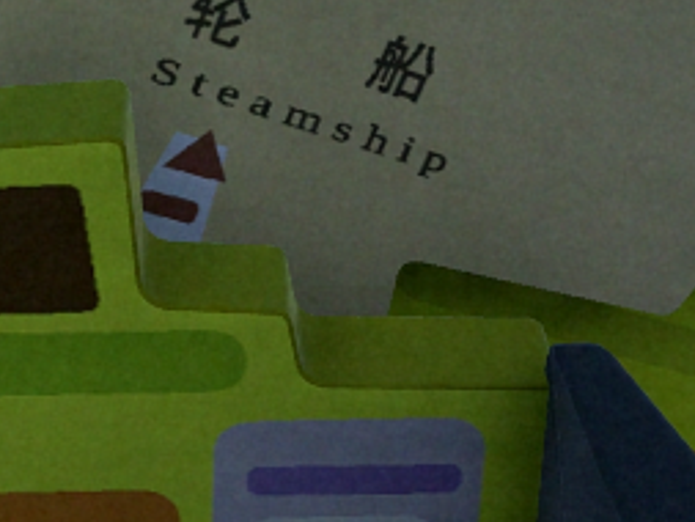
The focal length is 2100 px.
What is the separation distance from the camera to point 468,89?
0.157 meters

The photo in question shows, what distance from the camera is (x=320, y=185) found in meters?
0.159

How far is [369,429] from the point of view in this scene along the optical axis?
0.122 m

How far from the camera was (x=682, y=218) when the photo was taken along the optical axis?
164mm

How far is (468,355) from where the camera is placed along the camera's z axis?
12.3 cm

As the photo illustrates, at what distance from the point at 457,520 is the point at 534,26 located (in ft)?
0.147

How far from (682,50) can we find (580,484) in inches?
2.17

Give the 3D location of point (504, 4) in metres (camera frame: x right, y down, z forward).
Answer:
(0.011, -0.019, 0.154)

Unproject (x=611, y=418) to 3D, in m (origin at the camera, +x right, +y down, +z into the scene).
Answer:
(0.014, 0.008, 0.111)

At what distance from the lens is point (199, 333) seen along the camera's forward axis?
11.8 cm

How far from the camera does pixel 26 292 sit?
0.116 meters

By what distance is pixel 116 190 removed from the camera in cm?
11.3

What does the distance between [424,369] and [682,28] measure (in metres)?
0.046

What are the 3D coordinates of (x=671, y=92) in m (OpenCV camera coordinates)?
(0.024, -0.013, 0.159)

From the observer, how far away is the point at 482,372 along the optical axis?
122 millimetres

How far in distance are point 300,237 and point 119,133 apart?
5.0 cm

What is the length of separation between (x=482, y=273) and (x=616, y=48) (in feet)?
0.068
